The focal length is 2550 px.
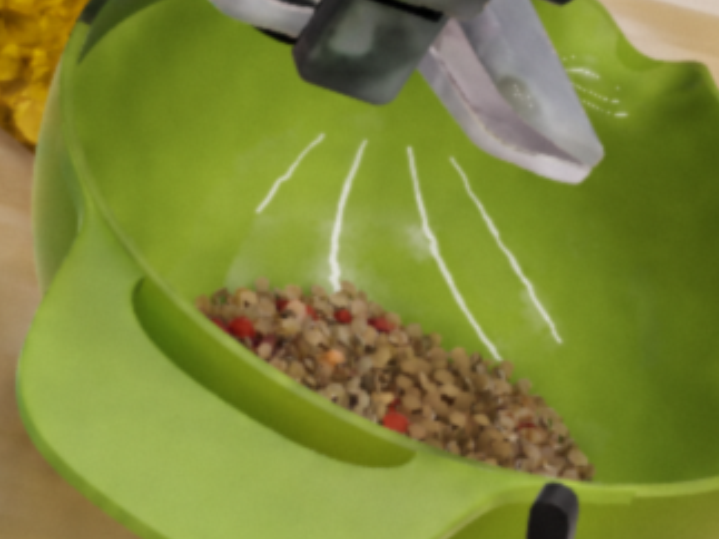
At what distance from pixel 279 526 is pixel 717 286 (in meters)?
0.19

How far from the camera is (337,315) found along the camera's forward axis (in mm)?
632

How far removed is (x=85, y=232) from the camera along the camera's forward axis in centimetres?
49.8

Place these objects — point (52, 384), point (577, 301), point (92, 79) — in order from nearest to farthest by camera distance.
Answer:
1. point (52, 384)
2. point (92, 79)
3. point (577, 301)

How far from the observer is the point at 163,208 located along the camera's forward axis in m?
0.62

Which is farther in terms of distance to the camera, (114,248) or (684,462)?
(684,462)

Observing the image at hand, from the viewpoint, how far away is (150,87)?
607 millimetres

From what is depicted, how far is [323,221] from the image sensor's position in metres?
0.65

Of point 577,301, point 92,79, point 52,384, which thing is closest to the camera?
point 52,384

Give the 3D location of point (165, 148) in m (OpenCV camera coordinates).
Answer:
(-0.047, -0.029, 0.617)

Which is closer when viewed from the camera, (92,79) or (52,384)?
(52,384)

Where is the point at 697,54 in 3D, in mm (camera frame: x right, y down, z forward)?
(109, -69, 823)

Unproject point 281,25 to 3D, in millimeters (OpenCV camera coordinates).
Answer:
(-15, -45, 475)

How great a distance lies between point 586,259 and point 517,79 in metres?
0.18

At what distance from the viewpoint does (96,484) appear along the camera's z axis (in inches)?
18.18

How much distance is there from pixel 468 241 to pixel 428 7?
0.650 ft

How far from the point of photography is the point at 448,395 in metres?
0.62

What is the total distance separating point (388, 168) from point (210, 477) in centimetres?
19.9

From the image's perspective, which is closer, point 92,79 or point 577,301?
point 92,79

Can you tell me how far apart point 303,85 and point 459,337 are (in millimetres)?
75

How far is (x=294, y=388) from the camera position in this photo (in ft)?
1.59

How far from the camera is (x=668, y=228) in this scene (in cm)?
63.5

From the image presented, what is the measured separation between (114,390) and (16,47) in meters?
0.20
